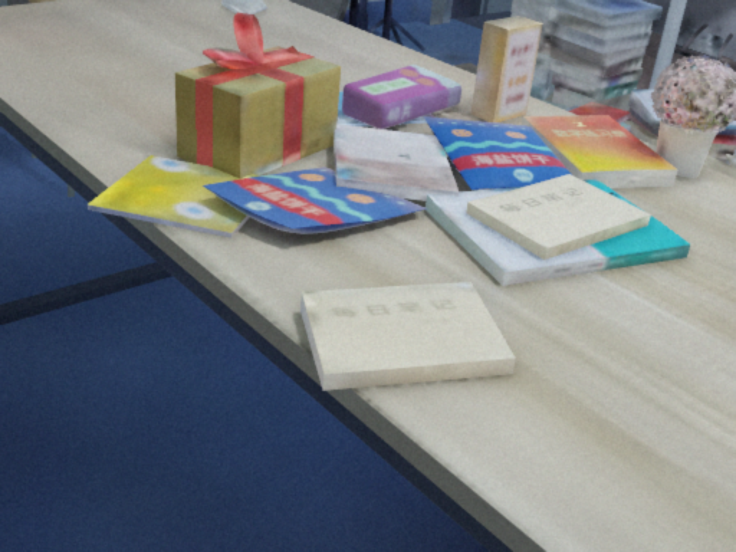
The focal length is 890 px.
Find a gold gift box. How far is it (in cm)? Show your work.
Location: (258, 130)
Edges: (175, 95), (338, 95)
Size in pixels = 338 - 175 = 163 px
Actual size: about 23.7 cm
Depth = focal length * actual size / size in pixels = 890 * 23.7 / 163 = 129.4 cm
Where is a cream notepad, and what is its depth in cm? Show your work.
Location: (433, 337)
Edges: (309, 341), (495, 325)
Size in pixels = sqrt((495 - 309)^2 + (341 - 325)^2) = 187 px
Actual size: about 19.2 cm
Depth = focal length * actual size / size in pixels = 890 * 19.2 / 187 = 91.4 cm
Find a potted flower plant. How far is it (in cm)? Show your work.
Location: (687, 115)
Edges: (693, 56), (693, 177)
Size in pixels = 177 - 56 = 121 px
Actual size: about 17.8 cm
Depth = focal length * actual size / size in pixels = 890 * 17.8 / 121 = 130.9 cm
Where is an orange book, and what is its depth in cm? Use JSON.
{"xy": [603, 144], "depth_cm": 136.1}
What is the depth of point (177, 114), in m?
1.22
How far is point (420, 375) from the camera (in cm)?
83.9
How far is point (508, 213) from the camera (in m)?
1.10
